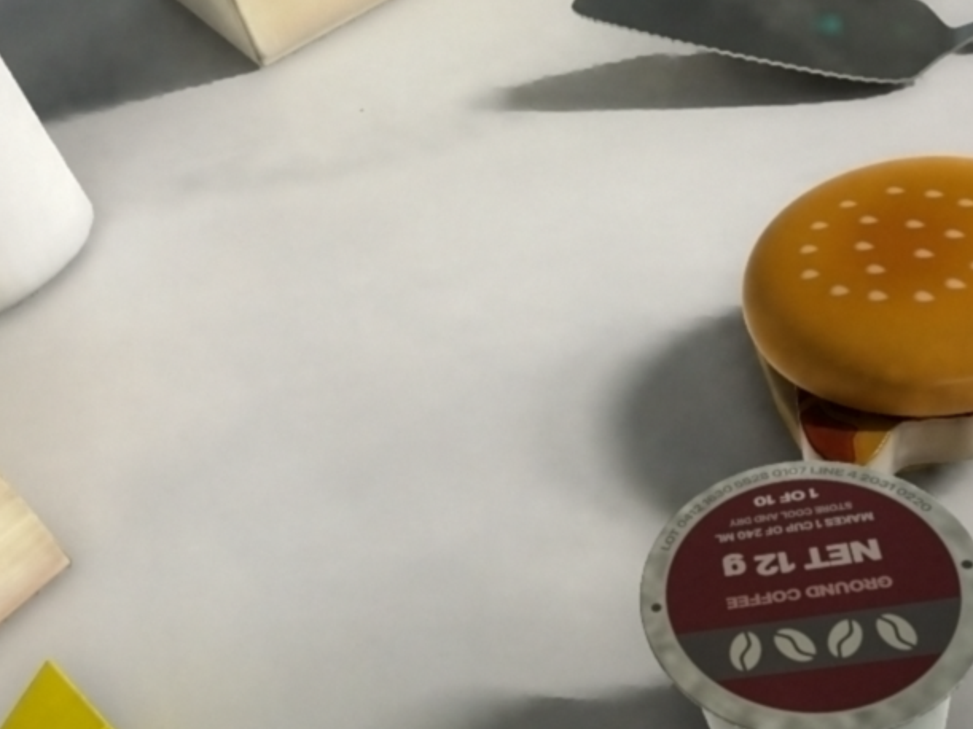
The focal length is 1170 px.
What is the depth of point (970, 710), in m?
0.20
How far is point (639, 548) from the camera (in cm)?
24.5
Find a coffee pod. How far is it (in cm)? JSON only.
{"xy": [830, 704], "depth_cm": 16.0}
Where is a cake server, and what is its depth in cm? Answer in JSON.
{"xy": [757, 19], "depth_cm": 35.3}
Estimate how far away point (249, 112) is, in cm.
43.8
